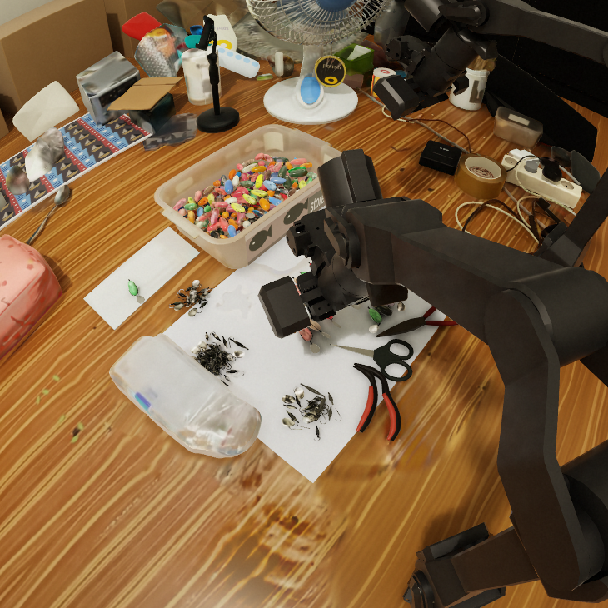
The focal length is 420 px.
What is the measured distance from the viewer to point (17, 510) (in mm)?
451

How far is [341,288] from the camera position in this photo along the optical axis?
16.28 inches

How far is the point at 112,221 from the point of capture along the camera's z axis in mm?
772

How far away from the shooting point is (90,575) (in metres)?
0.410

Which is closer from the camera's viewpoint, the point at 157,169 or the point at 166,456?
the point at 166,456

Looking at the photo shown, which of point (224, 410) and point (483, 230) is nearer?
point (224, 410)

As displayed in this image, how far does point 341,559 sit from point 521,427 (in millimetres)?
395

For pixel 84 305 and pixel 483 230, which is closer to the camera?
pixel 84 305

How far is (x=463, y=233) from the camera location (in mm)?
236

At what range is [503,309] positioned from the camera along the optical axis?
0.148 metres

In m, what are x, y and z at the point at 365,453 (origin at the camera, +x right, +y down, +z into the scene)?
(0.074, 0.192, 0.506)

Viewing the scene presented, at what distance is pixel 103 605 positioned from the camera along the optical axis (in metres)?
0.388

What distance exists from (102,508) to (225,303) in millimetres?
355

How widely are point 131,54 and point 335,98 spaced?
914 millimetres

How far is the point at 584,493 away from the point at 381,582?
1.315 feet

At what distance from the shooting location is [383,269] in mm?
282

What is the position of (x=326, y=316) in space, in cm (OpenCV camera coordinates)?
(2.7, 1.4, 49.2)
